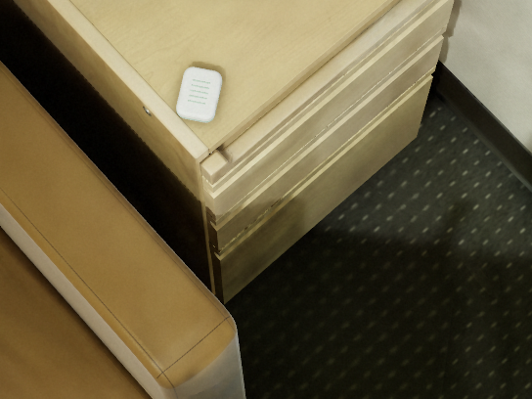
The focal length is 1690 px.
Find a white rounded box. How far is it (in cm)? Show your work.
Location: (203, 107)
Edge pixels: (193, 120), (204, 69)
Size in pixels = sqrt((204 - 193)^2 + (120 - 69)^2) = 52 px
True size: about 5.8 cm
Depth = focal length * true size / size in pixels = 1690 * 5.8 / 52 = 188.5 cm
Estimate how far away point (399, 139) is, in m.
2.439
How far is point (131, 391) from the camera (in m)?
2.025
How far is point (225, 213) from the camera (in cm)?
201.5
